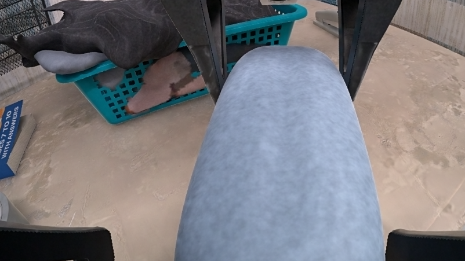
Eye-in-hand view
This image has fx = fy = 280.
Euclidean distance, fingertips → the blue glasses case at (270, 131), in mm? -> 42 mm
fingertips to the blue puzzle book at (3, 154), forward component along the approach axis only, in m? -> 0.196 m
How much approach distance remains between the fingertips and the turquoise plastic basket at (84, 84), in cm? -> 21.2 cm
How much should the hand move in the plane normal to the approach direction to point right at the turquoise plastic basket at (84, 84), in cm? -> 21.3 cm left; 7.8 cm up
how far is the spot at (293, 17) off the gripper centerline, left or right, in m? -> 0.041 m right
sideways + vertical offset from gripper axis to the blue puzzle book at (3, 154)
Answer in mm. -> 372 mm left; 15 mm down
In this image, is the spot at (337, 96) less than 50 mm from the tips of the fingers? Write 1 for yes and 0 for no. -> 0
